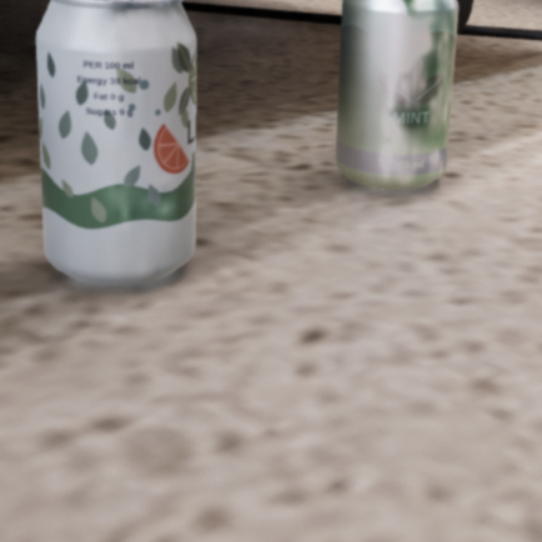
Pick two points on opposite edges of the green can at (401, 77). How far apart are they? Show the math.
Physical span ≈ 6.4 cm
Opposite edges: (339, 74), (453, 80)
Span in pixels = √((453 - 339)² + (80 - 74)²) = 114 px
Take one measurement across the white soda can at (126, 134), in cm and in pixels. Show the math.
Physical span ≈ 6.4 cm
Opposite edges: (39, 134), (196, 134)
Span in pixels = 196 - 39 = 157 px
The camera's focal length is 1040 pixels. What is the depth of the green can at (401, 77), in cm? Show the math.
Depth = focal length · physical span / span in pixels = 1040 · 6.4 / 114 = 58.4 cm
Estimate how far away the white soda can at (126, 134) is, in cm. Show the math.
Depth = focal length · physical span / span in pixels = 1040 · 6.4 / 157 = 42.4 cm
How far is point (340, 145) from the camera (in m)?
0.60
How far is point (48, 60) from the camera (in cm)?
41.6
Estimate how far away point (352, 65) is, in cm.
57.6
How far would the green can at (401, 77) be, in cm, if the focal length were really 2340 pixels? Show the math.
Depth = focal length · physical span / span in pixels = 2340 · 6.4 / 114 = 131.4 cm
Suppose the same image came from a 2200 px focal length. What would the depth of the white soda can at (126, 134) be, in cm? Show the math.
Depth = focal length · physical span / span in pixels = 2200 · 6.4 / 157 = 89.7 cm
